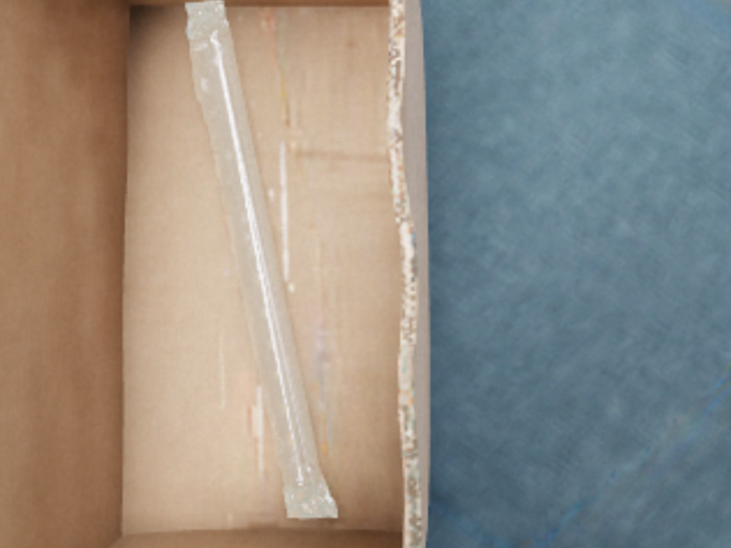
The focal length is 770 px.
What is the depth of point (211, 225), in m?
0.323
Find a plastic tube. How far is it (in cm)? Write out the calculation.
Pixel: (301, 495)
Edge pixels: (199, 2), (313, 517)
Size in pixels = sqrt((313 - 199)^2 + (517 - 2)^2) = 527 px
True size: about 21.5 cm
Depth = focal length * true size / size in pixels = 770 * 21.5 / 527 = 31.4 cm
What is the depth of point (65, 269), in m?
0.273
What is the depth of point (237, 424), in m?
0.318
